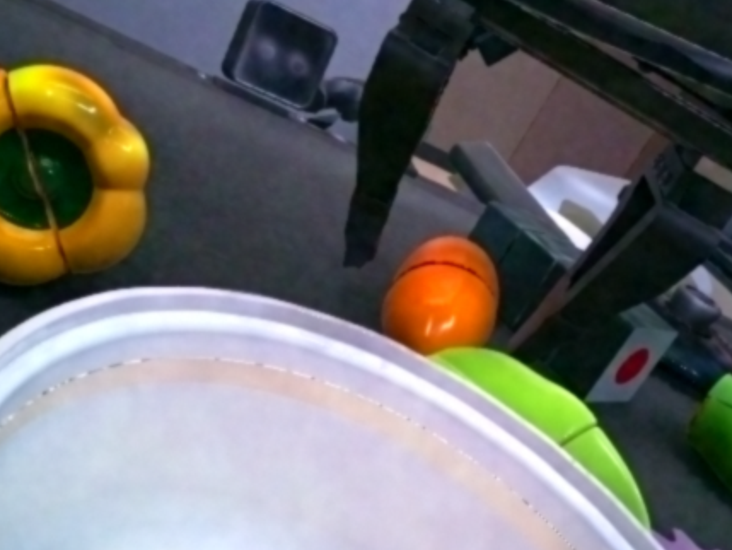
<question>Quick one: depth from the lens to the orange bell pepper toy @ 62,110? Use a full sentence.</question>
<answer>In camera coordinates, the orange bell pepper toy @ 62,110 has a depth of 21.0 centimeters.</answer>
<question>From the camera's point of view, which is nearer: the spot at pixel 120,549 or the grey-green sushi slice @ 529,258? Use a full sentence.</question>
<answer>Measured from the camera, the closer of the spot at pixel 120,549 and the grey-green sushi slice @ 529,258 is the spot at pixel 120,549.</answer>
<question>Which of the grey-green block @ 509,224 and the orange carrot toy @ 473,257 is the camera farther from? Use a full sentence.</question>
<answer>Ranking the grey-green block @ 509,224 and the orange carrot toy @ 473,257 by depth, the farther comes out as the grey-green block.</answer>
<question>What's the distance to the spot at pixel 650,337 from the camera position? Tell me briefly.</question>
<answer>The spot at pixel 650,337 sits 34.8 centimeters from the camera.</answer>
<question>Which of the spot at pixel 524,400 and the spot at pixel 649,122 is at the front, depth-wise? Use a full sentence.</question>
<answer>Of the spot at pixel 649,122 and the spot at pixel 524,400, the one nearer the lens is the spot at pixel 524,400.</answer>
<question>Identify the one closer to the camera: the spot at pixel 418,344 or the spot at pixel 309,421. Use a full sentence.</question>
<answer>Of the spot at pixel 309,421 and the spot at pixel 418,344, the one nearer the lens is the spot at pixel 309,421.</answer>
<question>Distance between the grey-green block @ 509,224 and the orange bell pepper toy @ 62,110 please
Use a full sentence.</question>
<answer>Between the grey-green block @ 509,224 and the orange bell pepper toy @ 62,110, the distance is 21.5 centimeters.</answer>
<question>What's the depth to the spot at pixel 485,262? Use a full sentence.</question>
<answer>Measured from the camera, the spot at pixel 485,262 is 30.7 centimeters away.</answer>
